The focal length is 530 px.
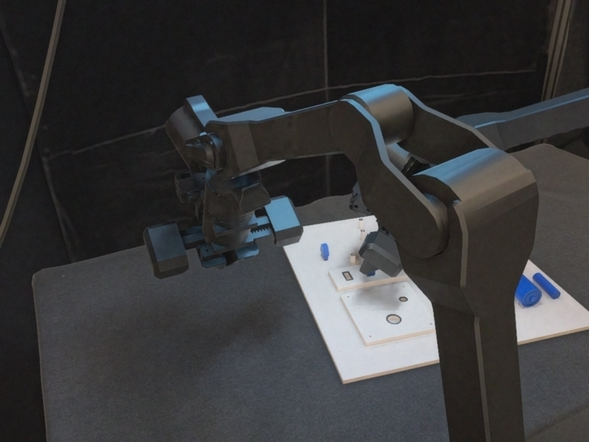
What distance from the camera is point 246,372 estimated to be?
0.693 m

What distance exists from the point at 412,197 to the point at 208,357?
0.508m

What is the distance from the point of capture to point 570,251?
0.912 metres

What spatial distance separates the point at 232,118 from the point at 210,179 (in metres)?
0.082

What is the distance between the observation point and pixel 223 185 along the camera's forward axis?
1.728 ft

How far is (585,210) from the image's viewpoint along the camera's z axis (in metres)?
1.034

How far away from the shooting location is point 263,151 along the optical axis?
1.461 feet

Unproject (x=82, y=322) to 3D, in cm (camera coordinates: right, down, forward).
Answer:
(-31.6, 15.0, 79.0)

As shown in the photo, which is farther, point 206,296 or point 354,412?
point 206,296

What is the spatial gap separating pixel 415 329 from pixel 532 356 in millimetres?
155

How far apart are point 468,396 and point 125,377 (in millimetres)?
495

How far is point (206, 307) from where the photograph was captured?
812 mm

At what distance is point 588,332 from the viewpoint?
0.738 m

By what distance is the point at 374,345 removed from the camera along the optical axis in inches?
28.30

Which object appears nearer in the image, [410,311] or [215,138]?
[215,138]

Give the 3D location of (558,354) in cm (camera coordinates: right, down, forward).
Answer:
(35.0, 17.7, 70.3)

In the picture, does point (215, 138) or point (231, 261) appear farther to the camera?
point (231, 261)

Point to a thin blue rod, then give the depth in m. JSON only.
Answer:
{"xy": [540, 278], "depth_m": 0.816}
